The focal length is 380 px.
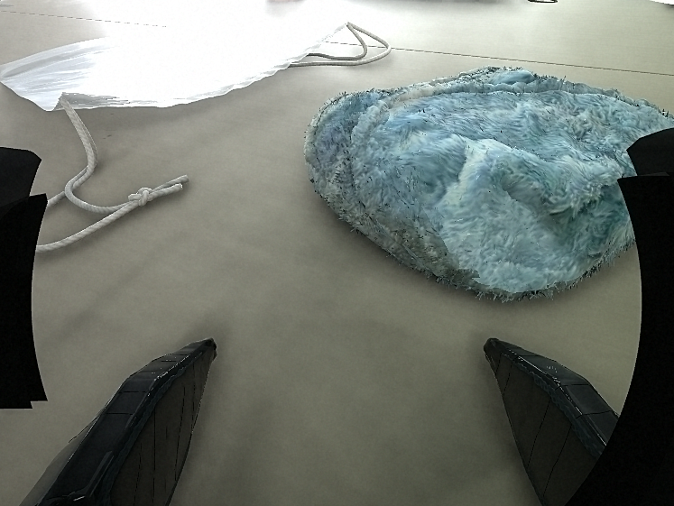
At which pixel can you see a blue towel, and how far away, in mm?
(494,141), 129 mm

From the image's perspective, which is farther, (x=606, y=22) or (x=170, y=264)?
(x=606, y=22)

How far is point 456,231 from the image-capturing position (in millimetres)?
120

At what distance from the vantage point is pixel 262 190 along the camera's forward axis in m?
0.188

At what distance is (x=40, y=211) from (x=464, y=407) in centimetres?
11.4

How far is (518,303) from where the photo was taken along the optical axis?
0.131 m

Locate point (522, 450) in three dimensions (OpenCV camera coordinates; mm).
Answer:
(45, 48, 92)

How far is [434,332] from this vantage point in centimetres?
12.5

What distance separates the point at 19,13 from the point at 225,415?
68.6cm

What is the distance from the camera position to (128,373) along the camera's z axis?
0.396 feet

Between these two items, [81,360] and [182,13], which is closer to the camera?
[81,360]

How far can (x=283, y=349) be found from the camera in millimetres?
124

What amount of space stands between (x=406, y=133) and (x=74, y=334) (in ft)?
0.449

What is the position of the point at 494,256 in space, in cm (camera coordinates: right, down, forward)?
(5.1, 0.1, 12.1)

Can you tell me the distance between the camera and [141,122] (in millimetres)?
251

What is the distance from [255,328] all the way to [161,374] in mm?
48

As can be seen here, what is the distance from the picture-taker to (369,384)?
0.373 ft

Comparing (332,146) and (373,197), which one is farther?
(332,146)
